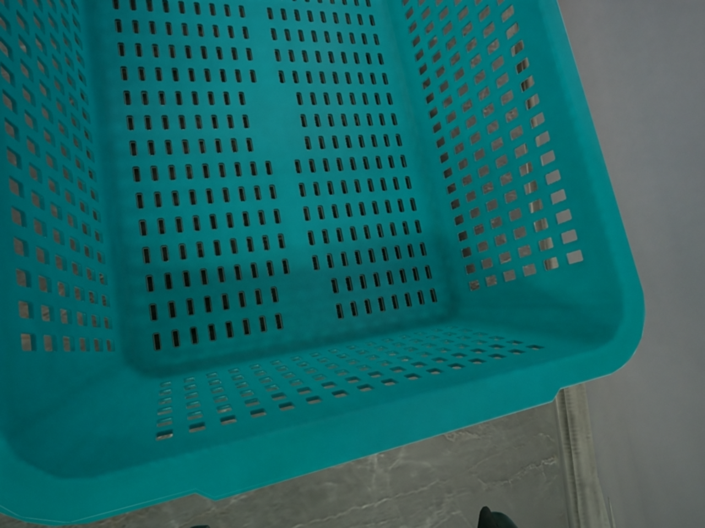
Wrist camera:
Operator: Which one is less deep in the scene, the spot at <322, 326> or the teal plastic basket @ <88, 436>?
Robot: teal plastic basket @ <88, 436>
Operator: Find the distance between the spot at <161, 229> and the camera. [millimetres] Number only.
Robot: 258
Operator: From the teal plastic basket @ <88, 436>, how far is the spot at <438, 158>, in millimetres? Number only.
Robot: 244
Operator: Of the spot at <122, 508> and the spot at <403, 259>, which sits deeper in the scene?
Robot: spot at <403, 259>
